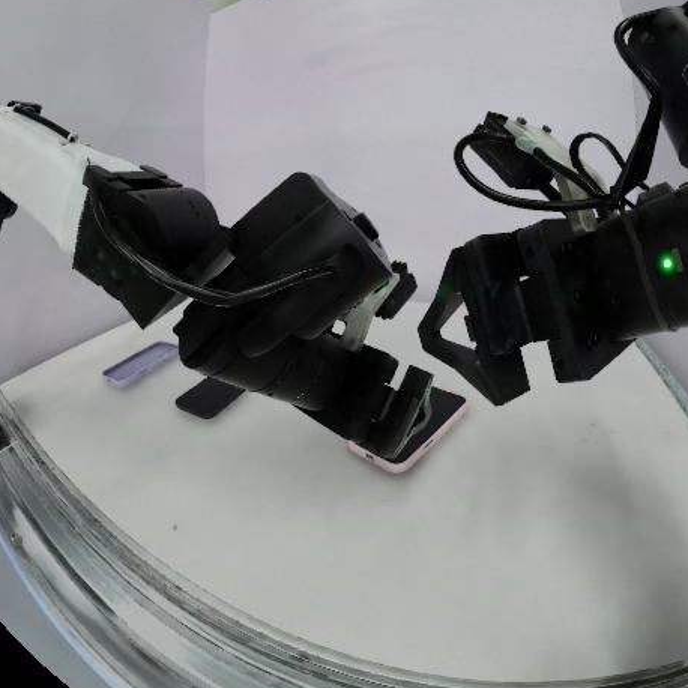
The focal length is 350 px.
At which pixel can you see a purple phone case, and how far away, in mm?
[141, 359], 568 mm

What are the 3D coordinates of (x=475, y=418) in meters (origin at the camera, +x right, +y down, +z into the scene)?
(0.156, 0.094, 0.395)

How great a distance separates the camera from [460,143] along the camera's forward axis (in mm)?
129

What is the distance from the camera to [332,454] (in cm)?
36.4

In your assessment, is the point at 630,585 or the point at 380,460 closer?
the point at 630,585

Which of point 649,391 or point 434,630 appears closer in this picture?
point 434,630

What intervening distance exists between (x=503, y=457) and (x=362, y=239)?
11.68 inches

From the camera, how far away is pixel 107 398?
45.7cm

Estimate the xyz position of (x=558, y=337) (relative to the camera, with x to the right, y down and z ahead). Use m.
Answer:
(0.080, 0.000, 0.113)

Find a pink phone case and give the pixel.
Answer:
(446, 424)

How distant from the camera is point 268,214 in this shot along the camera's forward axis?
0.150 metres

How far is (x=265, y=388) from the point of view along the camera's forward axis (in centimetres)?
19.9

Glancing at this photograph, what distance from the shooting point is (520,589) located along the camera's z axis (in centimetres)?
19.4

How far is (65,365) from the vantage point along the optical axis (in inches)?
21.51

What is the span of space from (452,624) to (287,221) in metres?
0.275

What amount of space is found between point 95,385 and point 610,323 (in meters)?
0.658

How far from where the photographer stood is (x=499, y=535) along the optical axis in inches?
9.64

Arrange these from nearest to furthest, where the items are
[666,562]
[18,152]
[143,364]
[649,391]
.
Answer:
1. [18,152]
2. [666,562]
3. [649,391]
4. [143,364]

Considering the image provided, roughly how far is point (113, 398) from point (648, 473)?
0.700m
